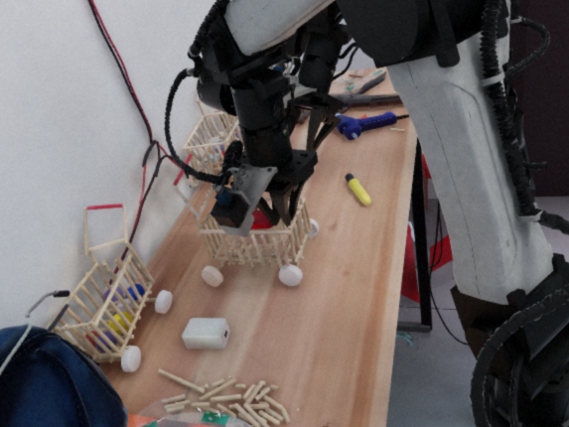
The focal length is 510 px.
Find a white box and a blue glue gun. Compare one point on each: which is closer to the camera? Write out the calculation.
White box: at (216, 328), depth ~ 62.2 cm
Blue glue gun: at (351, 129), depth ~ 95.7 cm
Compare the depths: 62.2 < 95.7
Answer: white box
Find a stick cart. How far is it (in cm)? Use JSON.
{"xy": [293, 272], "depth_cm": 66.5}
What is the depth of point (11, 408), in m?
0.46
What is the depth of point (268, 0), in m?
0.45
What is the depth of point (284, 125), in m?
0.60
